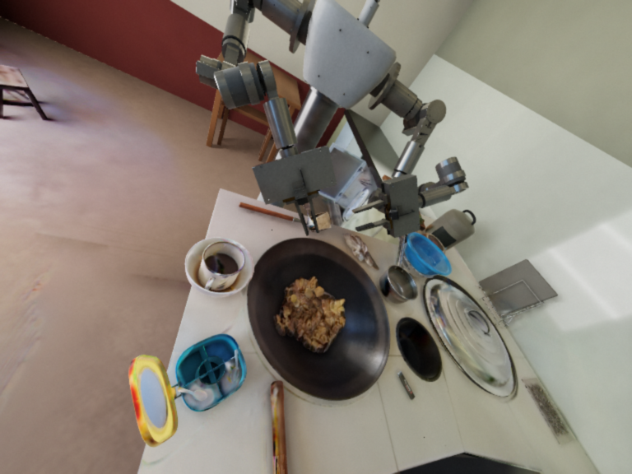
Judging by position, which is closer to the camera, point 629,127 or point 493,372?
point 493,372

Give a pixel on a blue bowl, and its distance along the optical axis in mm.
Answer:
(420, 251), 1280 mm

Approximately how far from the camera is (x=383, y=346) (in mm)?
816

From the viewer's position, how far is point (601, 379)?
1026mm

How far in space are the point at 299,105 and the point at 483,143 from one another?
5.187ft

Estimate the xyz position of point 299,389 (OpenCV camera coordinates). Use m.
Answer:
(-0.044, 0.399, 0.577)

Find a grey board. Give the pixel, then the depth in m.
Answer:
(515, 301), 1.308 m

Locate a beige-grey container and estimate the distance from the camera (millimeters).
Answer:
(461, 227), 1419 millimeters

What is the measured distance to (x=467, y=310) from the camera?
113.6 cm

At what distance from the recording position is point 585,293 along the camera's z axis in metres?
1.128

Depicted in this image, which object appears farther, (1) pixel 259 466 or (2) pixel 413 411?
(2) pixel 413 411

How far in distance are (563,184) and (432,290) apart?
3.352 feet

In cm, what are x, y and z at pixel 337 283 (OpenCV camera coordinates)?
(9.9, 21.1, 100.2)

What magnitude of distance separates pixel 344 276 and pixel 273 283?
0.334 meters

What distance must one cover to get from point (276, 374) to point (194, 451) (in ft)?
0.686

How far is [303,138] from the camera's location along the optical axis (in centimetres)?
99.4

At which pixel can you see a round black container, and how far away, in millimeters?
[411, 333], 1021 millimeters

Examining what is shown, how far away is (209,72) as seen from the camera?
0.587 m

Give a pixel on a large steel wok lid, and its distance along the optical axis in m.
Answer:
[480, 341], 1.021 m

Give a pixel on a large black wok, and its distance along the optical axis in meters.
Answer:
(276,272), 0.859 meters

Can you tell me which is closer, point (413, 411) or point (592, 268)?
point (413, 411)

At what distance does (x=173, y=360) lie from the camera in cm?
49.8

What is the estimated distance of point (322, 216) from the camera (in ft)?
3.352
